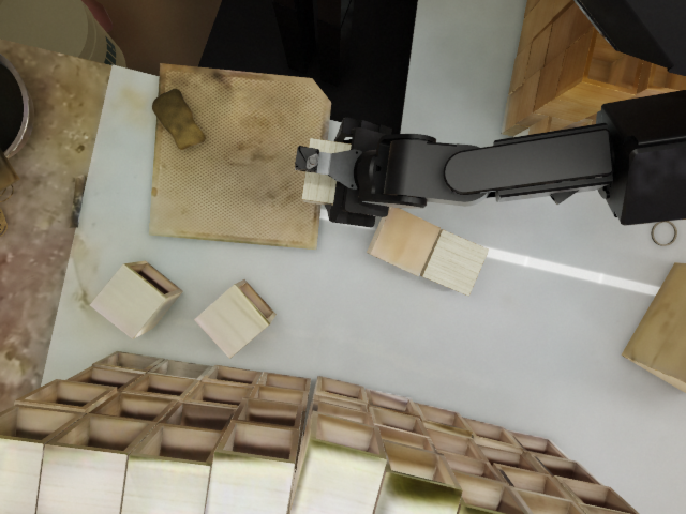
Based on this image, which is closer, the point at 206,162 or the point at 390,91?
the point at 206,162

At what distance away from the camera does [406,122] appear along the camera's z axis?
1.068 m

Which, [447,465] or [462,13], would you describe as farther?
[462,13]

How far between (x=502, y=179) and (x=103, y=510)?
0.533 metres

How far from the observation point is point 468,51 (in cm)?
106.5

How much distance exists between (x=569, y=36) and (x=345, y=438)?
0.758 meters

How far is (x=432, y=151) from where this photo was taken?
470 mm

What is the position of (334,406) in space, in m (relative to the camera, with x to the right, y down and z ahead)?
(-0.011, 0.213, 0.658)

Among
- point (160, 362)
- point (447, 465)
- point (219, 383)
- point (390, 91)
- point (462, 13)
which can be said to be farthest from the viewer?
point (390, 91)

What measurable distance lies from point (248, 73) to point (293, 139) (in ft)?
0.453

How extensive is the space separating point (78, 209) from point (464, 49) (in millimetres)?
880

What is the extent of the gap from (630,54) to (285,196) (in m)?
0.558

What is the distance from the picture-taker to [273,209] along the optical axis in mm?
814

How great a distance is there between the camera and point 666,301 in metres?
0.817

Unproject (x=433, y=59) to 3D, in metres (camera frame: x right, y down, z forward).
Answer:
(0.209, -0.455, 1.064)

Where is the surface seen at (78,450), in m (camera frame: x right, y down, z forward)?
(-0.278, 0.203, 0.485)

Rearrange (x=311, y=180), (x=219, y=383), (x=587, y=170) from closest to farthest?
(x=587, y=170) < (x=311, y=180) < (x=219, y=383)

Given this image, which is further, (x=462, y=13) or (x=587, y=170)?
(x=462, y=13)

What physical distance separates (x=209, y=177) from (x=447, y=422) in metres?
0.613

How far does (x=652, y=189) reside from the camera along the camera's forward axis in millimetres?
401

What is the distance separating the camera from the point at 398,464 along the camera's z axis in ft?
1.889

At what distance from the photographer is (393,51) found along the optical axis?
126.5 centimetres

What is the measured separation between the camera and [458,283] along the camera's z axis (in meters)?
0.753
